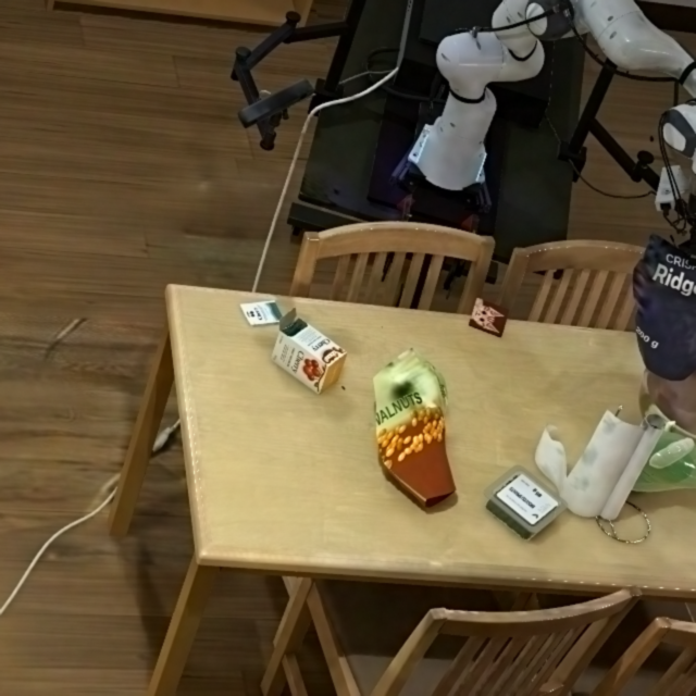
[request] I'd like the distance from the camera to the tea box at (310, 369). Report lengths in feet.
[reply] approx. 14.7 ft
[request] Camera-to-bag at (420, 442) range? Report lengths in feet.
[reply] approx. 14.3 ft
[request] Camera-to-surface at (161, 377) range? Report lengths in feet.
[reply] approx. 15.5 ft
